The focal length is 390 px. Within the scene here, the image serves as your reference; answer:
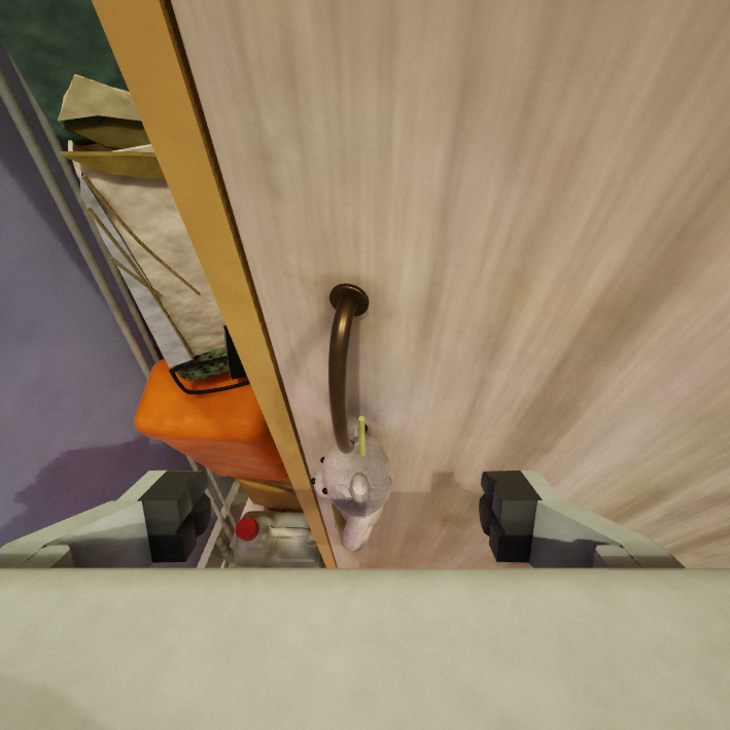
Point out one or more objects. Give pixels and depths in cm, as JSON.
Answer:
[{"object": "poles", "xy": [68, 216], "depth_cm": 46.0}]

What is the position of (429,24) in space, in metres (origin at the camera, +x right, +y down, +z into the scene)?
(0.016, -0.083, 0.098)

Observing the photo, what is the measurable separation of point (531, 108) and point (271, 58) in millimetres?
73

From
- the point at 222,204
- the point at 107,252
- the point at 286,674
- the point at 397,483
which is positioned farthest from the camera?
the point at 107,252

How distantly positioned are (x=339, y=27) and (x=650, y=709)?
142 millimetres

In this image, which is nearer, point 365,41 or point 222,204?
point 365,41

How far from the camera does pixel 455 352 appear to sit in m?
0.188

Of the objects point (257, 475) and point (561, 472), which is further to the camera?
point (257, 475)

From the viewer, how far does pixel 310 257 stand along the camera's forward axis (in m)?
0.163

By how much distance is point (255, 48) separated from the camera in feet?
0.361

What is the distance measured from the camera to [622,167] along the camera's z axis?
112 mm

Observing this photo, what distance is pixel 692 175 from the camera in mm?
110

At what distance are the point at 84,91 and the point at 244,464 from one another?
1.875ft

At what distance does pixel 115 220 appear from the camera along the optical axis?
1.227 ft

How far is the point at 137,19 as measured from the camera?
0.364 ft

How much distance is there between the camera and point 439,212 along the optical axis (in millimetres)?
135

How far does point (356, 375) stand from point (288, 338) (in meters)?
0.043

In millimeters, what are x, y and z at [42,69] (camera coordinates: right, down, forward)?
(-249, -227, 311)
